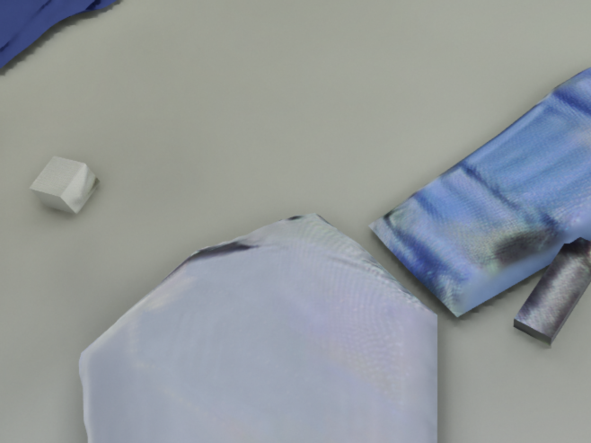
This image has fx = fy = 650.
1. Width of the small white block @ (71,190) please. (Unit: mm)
Around 35 mm across.
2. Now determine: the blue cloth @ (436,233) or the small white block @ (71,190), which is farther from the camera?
The small white block is farther.
